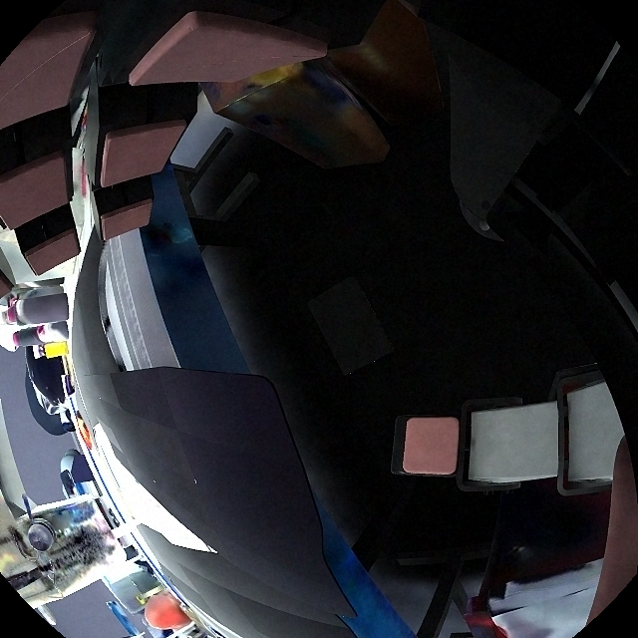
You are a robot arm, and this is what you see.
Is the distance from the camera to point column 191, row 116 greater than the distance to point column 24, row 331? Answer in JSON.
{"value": false}
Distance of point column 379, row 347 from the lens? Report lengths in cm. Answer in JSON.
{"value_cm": 81.3}
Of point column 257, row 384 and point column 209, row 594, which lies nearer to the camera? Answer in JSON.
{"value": "point column 257, row 384"}
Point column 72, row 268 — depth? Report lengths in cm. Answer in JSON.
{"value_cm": 27.5}
